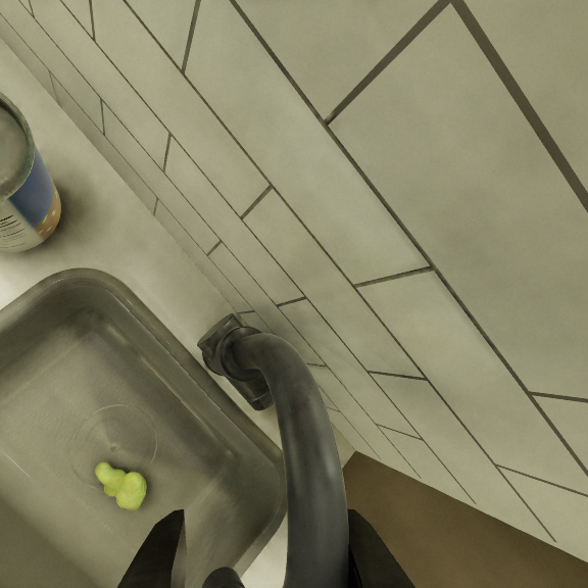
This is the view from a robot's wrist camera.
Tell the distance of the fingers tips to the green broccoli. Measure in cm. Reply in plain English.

Distance is 17.6 cm.

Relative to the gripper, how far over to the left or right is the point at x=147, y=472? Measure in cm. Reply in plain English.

That's 9.0 cm to the left.

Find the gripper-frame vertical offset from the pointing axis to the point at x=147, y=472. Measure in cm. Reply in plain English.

Shift 8.7 cm down.

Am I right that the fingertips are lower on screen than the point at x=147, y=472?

Yes.

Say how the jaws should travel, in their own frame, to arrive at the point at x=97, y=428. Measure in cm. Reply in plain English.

Go 12.8 cm to the left, 4.6 cm down and 14.9 cm forward.

